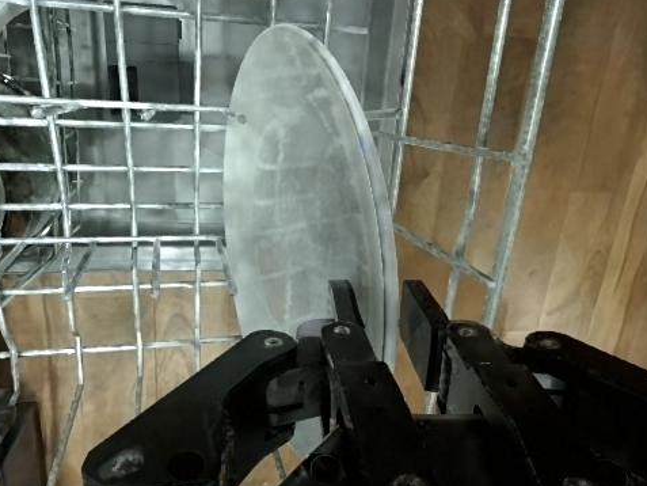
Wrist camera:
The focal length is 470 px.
Q: Say the depth of the spot at pixel [484, 257]. I need it in cm.
A: 109.9 cm.
Q: Compute the depth of the spot at pixel [586, 230] in camera coordinates. I need it in cm.
A: 115.4 cm.
Q: Tell me if the spot at pixel [440, 475] is farther away than the spot at pixel [627, 337].
A: No.
Q: What is the depth separation between the spot at pixel [366, 114] and the spot at pixel [448, 3], the farther of the two (cm)?
A: 65.8 cm.
Q: How much is the distance from the spot at pixel [440, 475] to the spot at pixel [484, 257] (cm)?
A: 107.0 cm.
